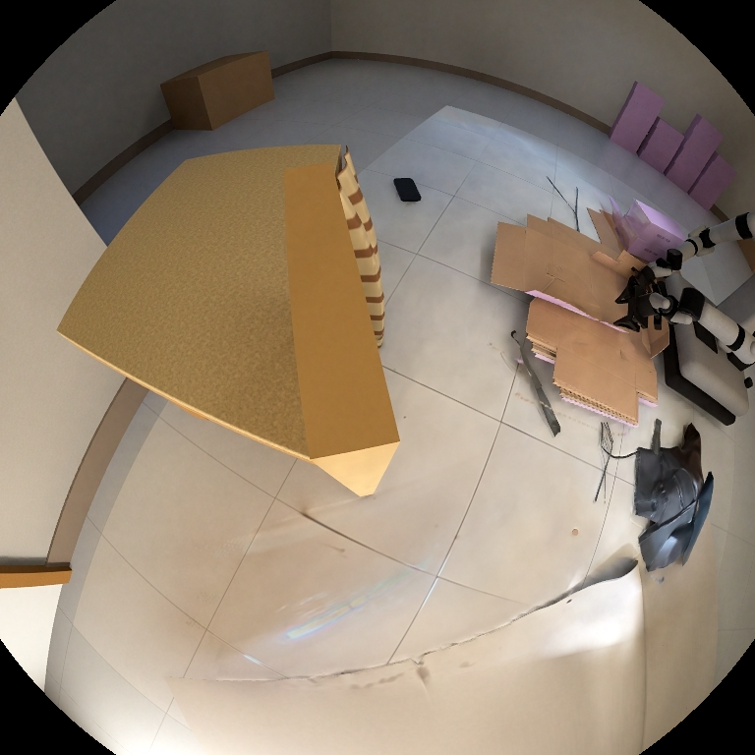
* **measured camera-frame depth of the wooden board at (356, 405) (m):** 0.101
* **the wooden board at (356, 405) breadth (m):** 0.029
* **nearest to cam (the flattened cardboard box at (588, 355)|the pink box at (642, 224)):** flattened cardboard box
